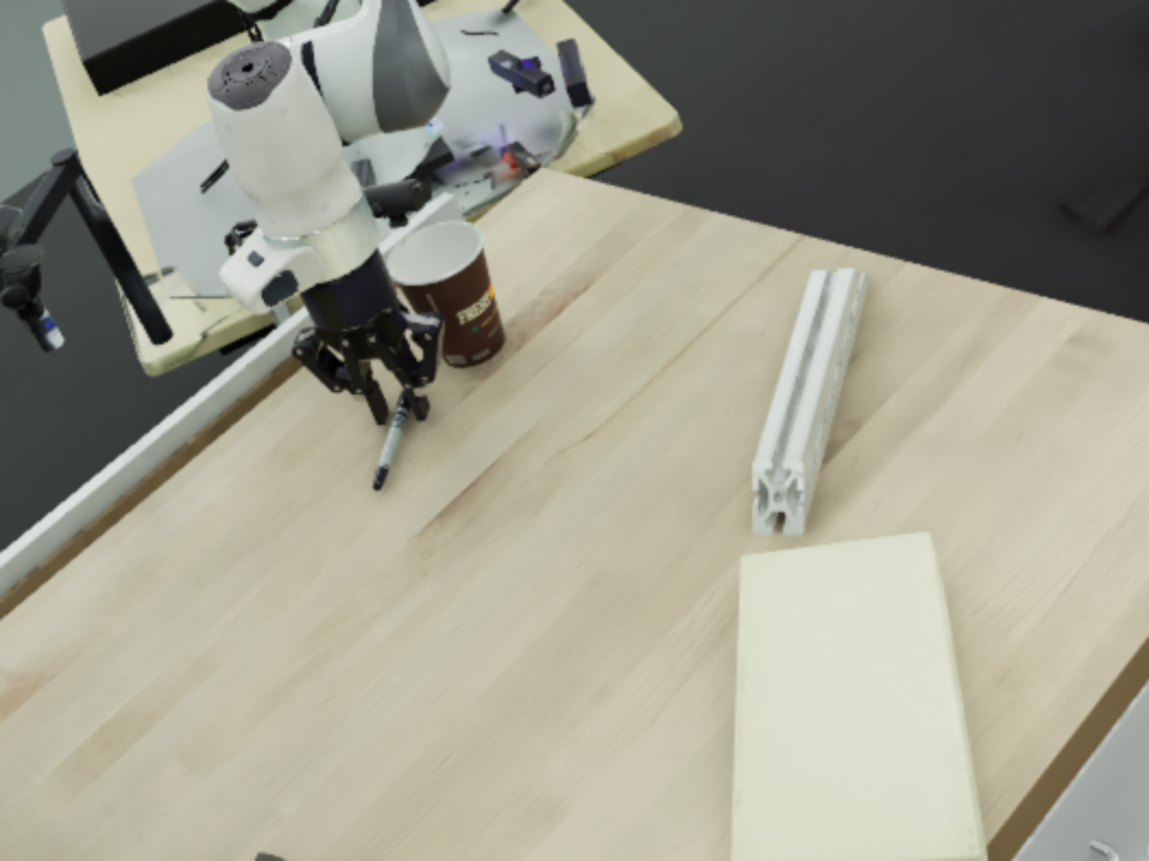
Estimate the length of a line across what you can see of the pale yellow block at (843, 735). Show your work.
Real size ~ 13.7 cm
Edges: (734, 750), (965, 720)
Size in pixels = sqrt((965 - 734)**2 + (750 - 720)**2) = 233 px
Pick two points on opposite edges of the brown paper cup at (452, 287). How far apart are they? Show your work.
Real size ~ 12.9 cm
Edges: (423, 229), (488, 359)
Size in pixels = sqrt((488 - 423)**2 + (359 - 229)**2) = 145 px
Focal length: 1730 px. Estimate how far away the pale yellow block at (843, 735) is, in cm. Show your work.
Depth = focal length * real size / size in pixels = 1730 * 13.7 / 233 = 101.7 cm
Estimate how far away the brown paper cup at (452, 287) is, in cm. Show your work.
Depth = focal length * real size / size in pixels = 1730 * 12.9 / 145 = 153.9 cm
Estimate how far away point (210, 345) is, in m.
1.93
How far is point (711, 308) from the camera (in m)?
1.49
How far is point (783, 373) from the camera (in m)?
1.33
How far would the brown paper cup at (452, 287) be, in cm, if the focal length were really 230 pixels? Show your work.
Depth = focal length * real size / size in pixels = 230 * 12.9 / 145 = 20.5 cm
